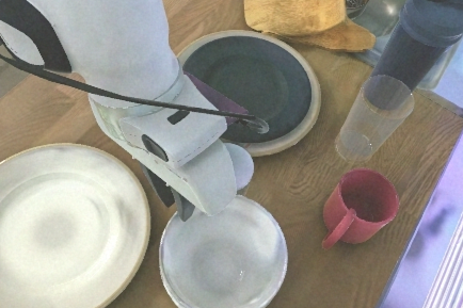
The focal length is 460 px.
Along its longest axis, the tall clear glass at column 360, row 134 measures 15.2 centimetres.
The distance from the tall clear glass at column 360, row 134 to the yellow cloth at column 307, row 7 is 29.5 centimetres.
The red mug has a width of 10.3 centimetres.
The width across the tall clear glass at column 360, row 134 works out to 6.7 centimetres.
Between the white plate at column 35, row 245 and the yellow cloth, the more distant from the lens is the yellow cloth.
